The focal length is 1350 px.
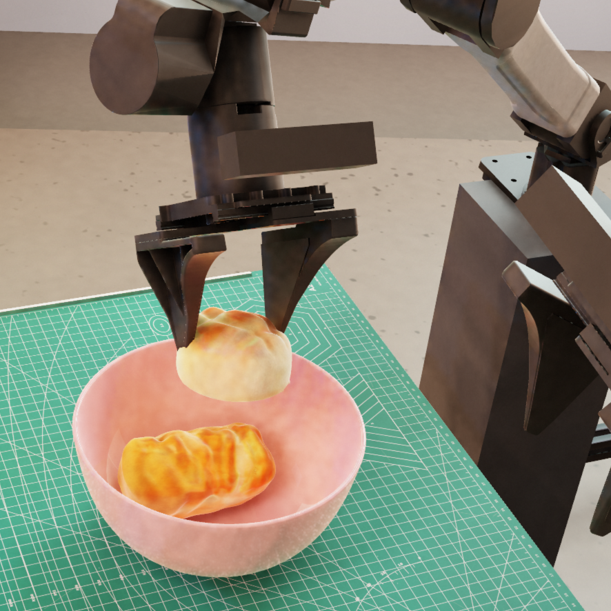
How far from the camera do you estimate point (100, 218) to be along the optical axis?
266.8 cm

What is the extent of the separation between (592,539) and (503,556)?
1.136m

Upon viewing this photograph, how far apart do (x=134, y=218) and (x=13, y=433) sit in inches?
65.58

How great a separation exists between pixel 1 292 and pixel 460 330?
124.4 centimetres

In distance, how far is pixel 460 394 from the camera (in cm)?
143.1

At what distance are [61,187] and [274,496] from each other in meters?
1.857

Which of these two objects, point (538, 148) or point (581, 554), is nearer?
point (538, 148)

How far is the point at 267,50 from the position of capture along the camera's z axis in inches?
33.79

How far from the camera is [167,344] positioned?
3.251 ft

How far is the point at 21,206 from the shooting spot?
105.26 inches

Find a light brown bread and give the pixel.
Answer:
(261, 354)

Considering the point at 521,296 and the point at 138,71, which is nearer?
the point at 521,296

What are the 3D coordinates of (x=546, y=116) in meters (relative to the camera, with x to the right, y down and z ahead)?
(0.210, -0.164, 1.192)

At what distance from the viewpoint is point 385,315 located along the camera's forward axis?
2.498m

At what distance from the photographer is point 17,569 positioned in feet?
3.038

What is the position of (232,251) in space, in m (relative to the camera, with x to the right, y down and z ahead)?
(-0.142, -0.105, 2.620)

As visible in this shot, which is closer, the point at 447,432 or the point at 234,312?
the point at 234,312

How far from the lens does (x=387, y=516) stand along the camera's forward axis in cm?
100.8
